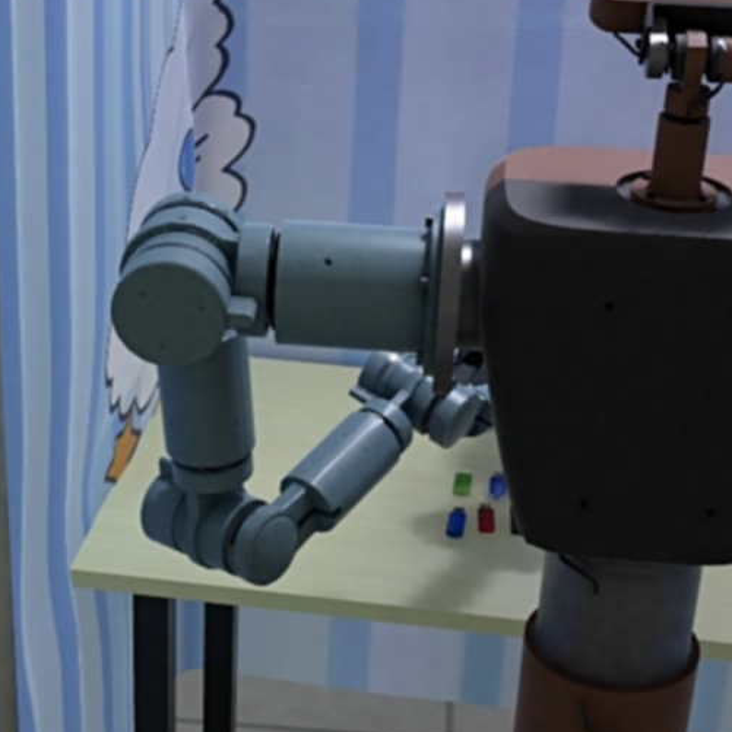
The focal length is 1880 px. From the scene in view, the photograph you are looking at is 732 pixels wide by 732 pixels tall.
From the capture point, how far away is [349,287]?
4.903 ft

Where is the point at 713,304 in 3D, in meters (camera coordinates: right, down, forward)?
(0.261, -0.046, 1.427)

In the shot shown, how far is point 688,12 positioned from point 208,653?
1.36 metres

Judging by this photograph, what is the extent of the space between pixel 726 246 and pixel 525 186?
0.17m

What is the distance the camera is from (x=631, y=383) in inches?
57.52

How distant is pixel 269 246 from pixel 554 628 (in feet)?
1.39

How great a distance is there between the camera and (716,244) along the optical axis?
4.634ft

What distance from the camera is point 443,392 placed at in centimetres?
152.4

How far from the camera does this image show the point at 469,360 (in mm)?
2000

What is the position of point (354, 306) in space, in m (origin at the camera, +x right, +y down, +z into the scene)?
(-0.009, -0.048, 1.497)

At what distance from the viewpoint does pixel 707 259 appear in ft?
4.63

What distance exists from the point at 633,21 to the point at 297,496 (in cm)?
52.4

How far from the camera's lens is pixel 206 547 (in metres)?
1.69

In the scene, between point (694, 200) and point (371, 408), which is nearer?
point (694, 200)

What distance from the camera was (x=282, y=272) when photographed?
4.908 feet

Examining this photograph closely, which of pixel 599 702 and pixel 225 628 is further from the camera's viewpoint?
pixel 225 628

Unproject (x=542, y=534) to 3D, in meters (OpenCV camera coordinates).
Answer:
(0.144, 0.137, 1.538)

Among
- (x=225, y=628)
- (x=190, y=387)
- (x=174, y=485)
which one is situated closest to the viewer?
(x=190, y=387)

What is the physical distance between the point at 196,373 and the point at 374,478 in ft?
0.75

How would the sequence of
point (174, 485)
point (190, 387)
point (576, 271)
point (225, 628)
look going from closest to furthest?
point (576, 271) < point (190, 387) < point (174, 485) < point (225, 628)

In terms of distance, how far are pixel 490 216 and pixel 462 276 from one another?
6.1cm

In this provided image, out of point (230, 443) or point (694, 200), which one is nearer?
point (694, 200)

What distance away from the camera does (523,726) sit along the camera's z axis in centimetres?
170.0
